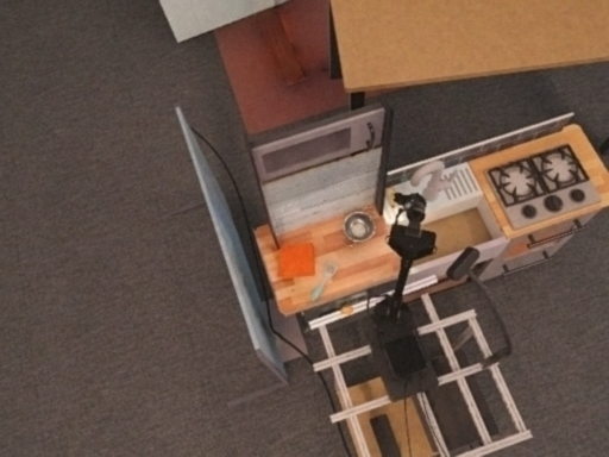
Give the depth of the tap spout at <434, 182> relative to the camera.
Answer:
5.3 feet.
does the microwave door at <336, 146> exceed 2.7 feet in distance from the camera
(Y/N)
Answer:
Y.
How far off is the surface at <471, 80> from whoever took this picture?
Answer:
8.2 feet.
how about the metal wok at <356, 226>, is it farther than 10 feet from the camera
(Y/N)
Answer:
N.
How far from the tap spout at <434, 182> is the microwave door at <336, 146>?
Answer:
1.3 feet.
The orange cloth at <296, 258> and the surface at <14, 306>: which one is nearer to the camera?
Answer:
The orange cloth at <296, 258>.
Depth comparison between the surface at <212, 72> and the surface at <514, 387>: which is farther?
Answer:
The surface at <212, 72>.
